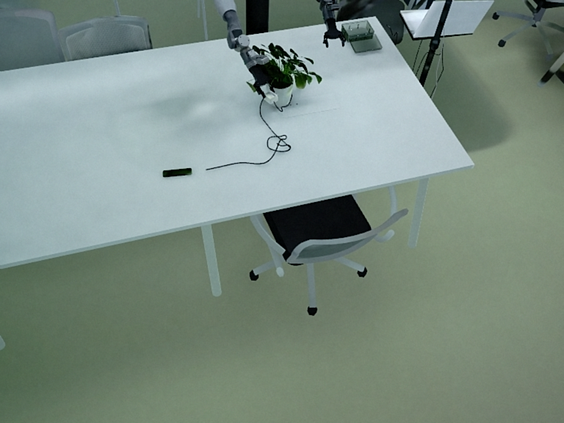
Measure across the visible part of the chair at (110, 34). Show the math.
Actual span ≈ 45.3 cm
Edge pixels: (60, 42), (149, 29)
Span in pixels = √((149 − 60)² + (42 − 29)²) = 90 px
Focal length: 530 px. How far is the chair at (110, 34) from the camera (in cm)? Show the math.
Distance from the camera = focal length × actual span ÷ span in pixels = 530 × 45.3 ÷ 90 = 266.8 cm
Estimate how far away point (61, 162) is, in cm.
234.8
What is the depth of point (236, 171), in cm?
236.3
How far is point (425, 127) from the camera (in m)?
2.579
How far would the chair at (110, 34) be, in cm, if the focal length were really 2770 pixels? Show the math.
Distance from the camera = focal length × actual span ÷ span in pixels = 2770 × 45.3 ÷ 90 = 1394.2 cm
